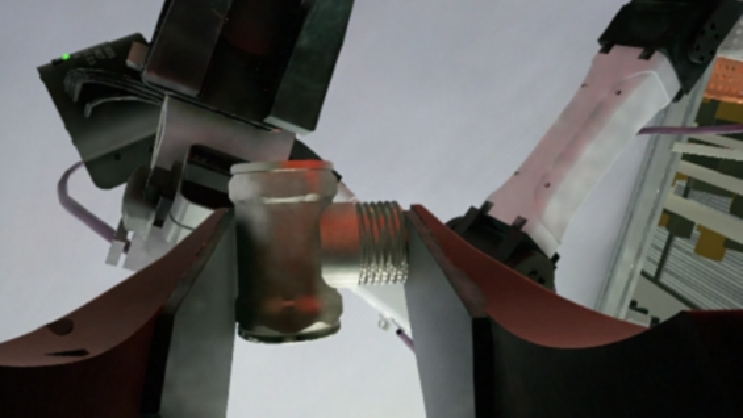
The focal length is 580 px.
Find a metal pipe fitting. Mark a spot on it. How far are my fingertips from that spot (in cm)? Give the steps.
Where the fingertips would meet: at (319, 203), depth ≈ 14.3 cm
Metal pipe fitting: at (330, 250), depth ≈ 13.4 cm
Forward = object depth − fingertip depth = 13.4 − 14.3 = -0.9 cm
Right of the fingertips ≈ 0.3 cm
Down from the fingertips ≈ 1.0 cm
Distance = √(forward² + right² + down²) = √((-0.9)² + 0.3² + 1.0²) = 1.4 cm
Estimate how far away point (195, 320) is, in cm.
9.9
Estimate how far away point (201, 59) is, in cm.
22.0
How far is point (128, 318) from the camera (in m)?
0.08
